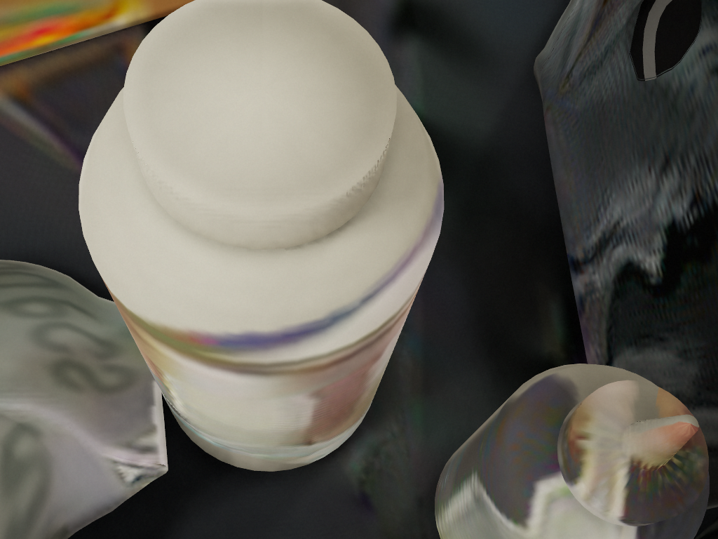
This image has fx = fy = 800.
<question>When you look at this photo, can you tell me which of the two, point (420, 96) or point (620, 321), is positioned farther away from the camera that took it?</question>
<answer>Point (420, 96)</answer>
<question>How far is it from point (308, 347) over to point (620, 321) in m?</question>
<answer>0.182 m</answer>
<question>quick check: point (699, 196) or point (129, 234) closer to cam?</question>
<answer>Point (129, 234)</answer>
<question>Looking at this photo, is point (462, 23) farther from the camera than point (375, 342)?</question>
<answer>Yes</answer>
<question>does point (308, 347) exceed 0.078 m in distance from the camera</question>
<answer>Yes</answer>
